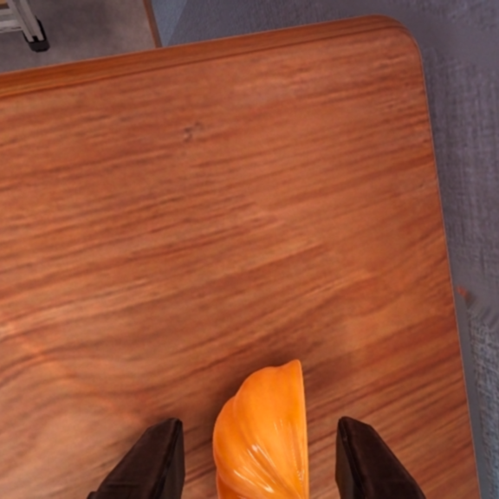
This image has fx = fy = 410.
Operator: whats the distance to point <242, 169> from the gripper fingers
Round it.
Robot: 4 inches
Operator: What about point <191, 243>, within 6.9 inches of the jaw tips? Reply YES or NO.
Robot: YES
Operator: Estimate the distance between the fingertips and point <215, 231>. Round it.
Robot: 3 inches
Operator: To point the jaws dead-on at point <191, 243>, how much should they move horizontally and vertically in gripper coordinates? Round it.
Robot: left: 1 inch, up: 3 inches
